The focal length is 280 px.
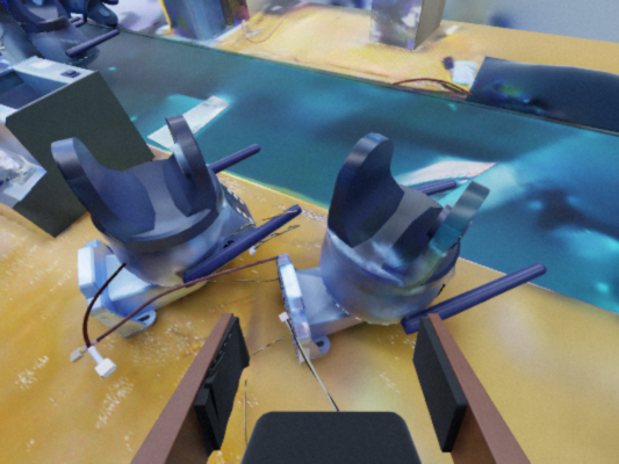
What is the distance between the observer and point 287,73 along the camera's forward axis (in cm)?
65.4

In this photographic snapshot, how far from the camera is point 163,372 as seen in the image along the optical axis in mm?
287

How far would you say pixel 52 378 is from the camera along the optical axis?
0.966 ft

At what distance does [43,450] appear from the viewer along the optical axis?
25.9 centimetres

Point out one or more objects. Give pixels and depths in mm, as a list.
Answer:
- white paper slip (203, 117): 557 mm

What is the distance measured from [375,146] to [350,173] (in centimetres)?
2.4

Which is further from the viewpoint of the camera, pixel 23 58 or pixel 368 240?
pixel 23 58

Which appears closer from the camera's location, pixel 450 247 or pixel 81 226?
pixel 450 247

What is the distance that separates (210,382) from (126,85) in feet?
2.61

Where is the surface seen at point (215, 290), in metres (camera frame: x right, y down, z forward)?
(-0.110, 0.069, 0.335)

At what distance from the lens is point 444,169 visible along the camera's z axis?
41.3cm

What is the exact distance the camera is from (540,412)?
234 mm

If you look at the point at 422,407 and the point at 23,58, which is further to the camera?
the point at 23,58

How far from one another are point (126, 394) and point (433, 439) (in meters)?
0.29

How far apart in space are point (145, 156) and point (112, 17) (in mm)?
726

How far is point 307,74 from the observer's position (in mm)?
645

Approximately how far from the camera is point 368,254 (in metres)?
0.20

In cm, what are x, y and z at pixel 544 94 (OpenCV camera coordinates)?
(45.1, -26.5, 49.7)
